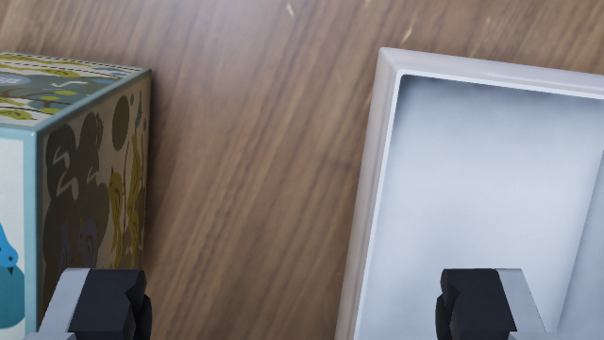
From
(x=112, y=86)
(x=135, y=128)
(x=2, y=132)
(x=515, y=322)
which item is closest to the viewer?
(x=515, y=322)

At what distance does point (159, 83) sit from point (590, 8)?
0.195 meters

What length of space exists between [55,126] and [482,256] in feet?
0.694

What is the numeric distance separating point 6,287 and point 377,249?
0.178 m

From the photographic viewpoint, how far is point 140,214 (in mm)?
314

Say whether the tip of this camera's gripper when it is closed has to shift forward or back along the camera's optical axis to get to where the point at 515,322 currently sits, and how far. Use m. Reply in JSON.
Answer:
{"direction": "back", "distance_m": 0.019}

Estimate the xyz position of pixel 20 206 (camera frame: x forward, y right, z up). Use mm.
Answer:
(187, -79, -10)

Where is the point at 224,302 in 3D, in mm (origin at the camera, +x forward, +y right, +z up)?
(336, -39, -67)

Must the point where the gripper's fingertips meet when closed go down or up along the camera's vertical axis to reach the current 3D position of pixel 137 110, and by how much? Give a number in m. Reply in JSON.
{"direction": "up", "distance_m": 0.049}

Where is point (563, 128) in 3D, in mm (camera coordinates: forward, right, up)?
(303, 120, 19)

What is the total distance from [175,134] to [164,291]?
0.082 m

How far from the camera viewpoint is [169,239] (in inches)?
12.91

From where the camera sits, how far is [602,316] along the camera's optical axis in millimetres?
286

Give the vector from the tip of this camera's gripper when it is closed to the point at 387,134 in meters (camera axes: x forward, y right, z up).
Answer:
(0.096, 0.031, 0.036)

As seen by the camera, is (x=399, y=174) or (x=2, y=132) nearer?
(x=2, y=132)

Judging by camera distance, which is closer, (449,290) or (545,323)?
(449,290)

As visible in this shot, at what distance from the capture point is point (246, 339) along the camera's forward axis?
342 millimetres

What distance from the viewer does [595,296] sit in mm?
294

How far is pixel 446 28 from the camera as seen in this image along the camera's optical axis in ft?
0.969

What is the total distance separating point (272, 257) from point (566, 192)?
0.471ft

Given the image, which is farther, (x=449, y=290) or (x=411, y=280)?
(x=411, y=280)

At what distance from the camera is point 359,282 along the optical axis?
0.846 ft

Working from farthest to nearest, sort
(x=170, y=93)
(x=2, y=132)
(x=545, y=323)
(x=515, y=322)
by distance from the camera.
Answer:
1. (x=545, y=323)
2. (x=170, y=93)
3. (x=2, y=132)
4. (x=515, y=322)

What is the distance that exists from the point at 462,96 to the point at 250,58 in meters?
0.098

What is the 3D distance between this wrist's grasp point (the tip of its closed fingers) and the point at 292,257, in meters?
0.195

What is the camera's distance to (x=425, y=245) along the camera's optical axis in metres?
0.321

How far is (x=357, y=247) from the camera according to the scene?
282 millimetres
